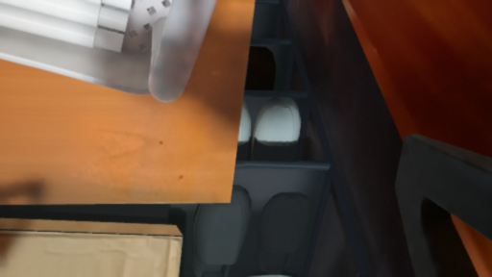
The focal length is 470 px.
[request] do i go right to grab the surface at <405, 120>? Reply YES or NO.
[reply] YES
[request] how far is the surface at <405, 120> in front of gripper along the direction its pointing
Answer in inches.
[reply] 7.4 inches
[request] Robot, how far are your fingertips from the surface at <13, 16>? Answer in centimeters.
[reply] 28.3 centimeters
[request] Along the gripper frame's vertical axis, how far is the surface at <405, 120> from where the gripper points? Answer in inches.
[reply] 3.8 inches down
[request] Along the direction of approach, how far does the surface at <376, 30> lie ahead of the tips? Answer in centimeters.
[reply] 28.4 centimeters
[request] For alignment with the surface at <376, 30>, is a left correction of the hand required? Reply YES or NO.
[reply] NO
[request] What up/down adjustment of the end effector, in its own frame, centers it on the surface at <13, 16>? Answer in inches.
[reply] 1.6 inches down
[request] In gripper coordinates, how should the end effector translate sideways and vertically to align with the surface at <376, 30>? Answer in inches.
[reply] 4.6 inches right and 2.6 inches down
